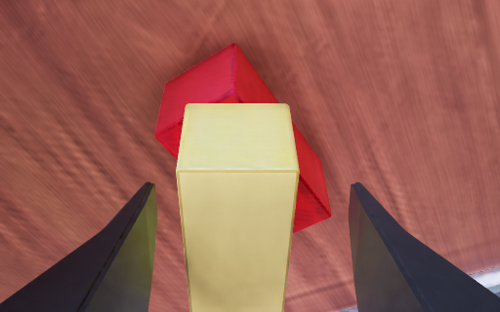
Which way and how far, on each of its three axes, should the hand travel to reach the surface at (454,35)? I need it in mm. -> 65 millimeters right, then 42 millimeters up, then 34 millimeters forward.
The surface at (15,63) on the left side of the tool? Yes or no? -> Yes.
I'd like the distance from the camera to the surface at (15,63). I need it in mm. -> 162 millimeters.
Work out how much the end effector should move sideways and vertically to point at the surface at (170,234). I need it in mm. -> 36 millimeters left, then 46 millimeters down.
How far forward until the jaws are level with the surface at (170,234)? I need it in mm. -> 60 millimeters.
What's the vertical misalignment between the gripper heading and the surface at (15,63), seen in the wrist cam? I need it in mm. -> 33 millimeters up.
